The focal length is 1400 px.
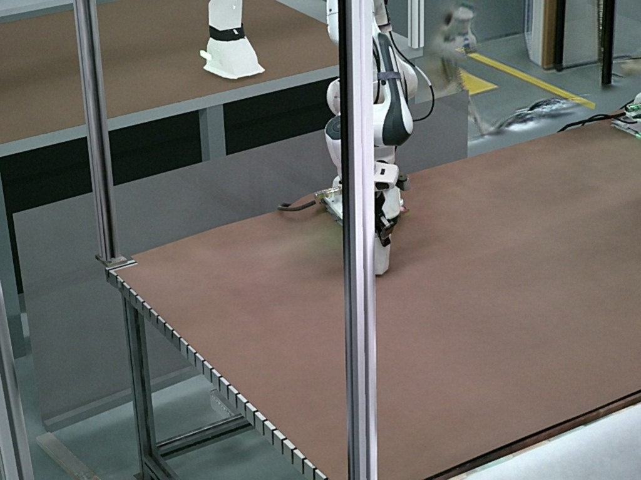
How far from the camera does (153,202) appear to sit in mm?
4104

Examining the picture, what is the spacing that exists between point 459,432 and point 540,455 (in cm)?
16.8

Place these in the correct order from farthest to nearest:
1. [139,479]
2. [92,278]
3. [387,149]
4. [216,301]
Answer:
[92,278] > [139,479] > [387,149] > [216,301]

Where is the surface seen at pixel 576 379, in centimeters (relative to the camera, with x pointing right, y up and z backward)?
(54.0, -29.5, -294.9)

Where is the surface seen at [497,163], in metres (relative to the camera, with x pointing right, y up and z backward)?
(0.504, 0.218, -3.978)

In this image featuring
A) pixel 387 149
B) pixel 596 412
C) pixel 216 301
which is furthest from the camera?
pixel 387 149

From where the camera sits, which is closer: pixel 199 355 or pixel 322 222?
pixel 199 355

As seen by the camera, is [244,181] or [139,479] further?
[244,181]

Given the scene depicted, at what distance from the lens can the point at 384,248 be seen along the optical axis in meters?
3.36

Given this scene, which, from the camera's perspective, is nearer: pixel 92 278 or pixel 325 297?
pixel 325 297

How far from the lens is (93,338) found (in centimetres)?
416.4

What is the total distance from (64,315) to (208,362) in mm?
1143

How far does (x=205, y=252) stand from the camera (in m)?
3.53

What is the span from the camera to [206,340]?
3137mm

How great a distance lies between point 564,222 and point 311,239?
65.7cm

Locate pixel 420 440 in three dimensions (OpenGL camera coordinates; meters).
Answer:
(0.197, -0.397, -2.767)

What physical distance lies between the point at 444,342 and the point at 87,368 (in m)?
1.47

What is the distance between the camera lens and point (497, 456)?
2727 mm

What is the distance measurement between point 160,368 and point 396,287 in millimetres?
1248

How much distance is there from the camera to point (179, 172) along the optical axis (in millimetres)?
4118

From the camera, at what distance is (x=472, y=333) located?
3.13 metres

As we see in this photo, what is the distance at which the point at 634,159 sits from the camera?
3.98 metres

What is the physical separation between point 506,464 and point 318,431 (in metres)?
0.38
